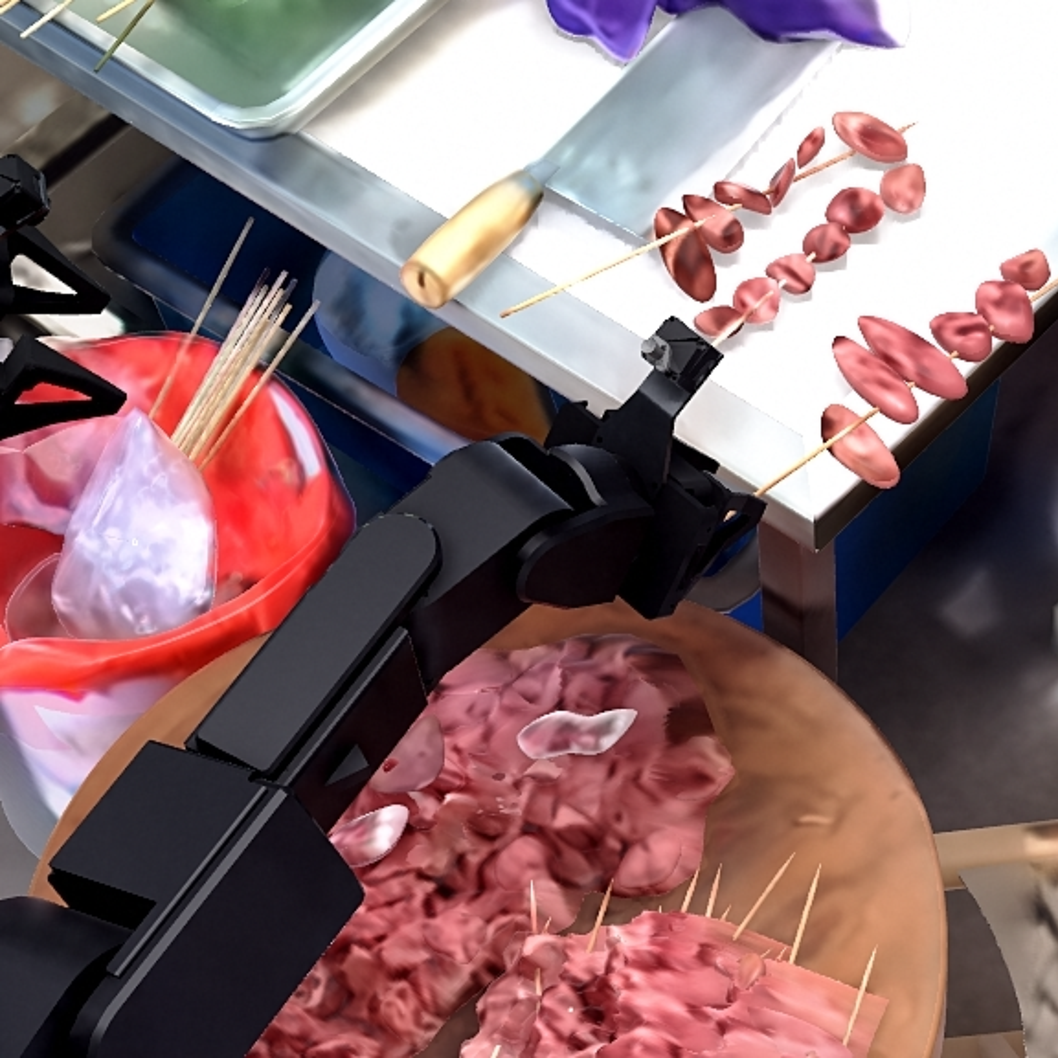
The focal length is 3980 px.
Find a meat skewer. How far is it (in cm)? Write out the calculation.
Pixel: (895, 348)
Edges: (865, 314), (956, 398)
Span in the image = √((956 − 865)² + (398 − 314)²) = 124 px
True span ≈ 6.7 cm
Distance = focal length × true span ÷ span in the image = 3980 × 6.7 ÷ 124 = 215.0 cm
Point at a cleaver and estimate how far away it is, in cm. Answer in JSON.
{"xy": [608, 168], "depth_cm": 217.5}
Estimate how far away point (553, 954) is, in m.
1.988
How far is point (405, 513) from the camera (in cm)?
184.8
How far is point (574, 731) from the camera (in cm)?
206.5
